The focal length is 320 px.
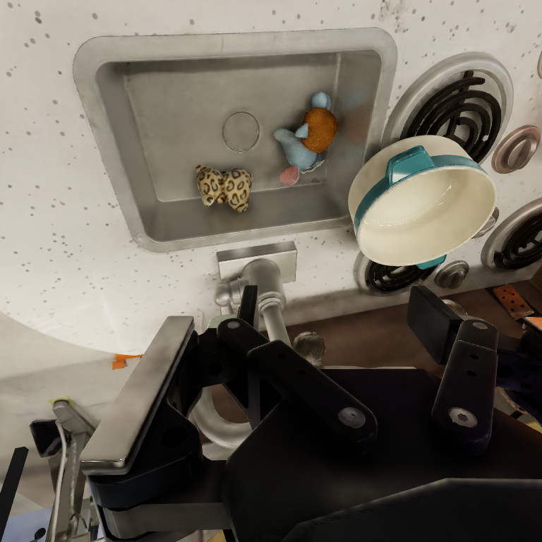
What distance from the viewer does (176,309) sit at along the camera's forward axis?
40.3 cm

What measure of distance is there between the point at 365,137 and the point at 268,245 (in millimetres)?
148

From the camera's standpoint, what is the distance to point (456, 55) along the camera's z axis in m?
0.28

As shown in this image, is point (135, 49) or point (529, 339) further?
point (135, 49)

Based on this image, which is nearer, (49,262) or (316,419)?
(316,419)

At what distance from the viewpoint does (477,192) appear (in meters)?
0.31

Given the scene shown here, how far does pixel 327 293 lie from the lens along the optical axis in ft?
1.48

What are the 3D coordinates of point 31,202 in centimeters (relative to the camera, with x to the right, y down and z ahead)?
(-20.8, -6.0, 27.6)

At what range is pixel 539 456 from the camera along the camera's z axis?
70 millimetres

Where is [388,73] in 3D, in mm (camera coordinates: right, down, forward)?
(100, -168, 270)

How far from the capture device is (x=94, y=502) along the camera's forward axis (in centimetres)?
6.7

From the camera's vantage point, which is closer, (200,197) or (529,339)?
(529,339)

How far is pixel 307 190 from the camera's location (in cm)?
39.5

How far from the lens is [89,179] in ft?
0.90

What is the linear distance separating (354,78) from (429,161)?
11.9 centimetres

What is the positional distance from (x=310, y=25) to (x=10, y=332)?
51.97 inches

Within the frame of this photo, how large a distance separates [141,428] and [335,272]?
37.3 cm
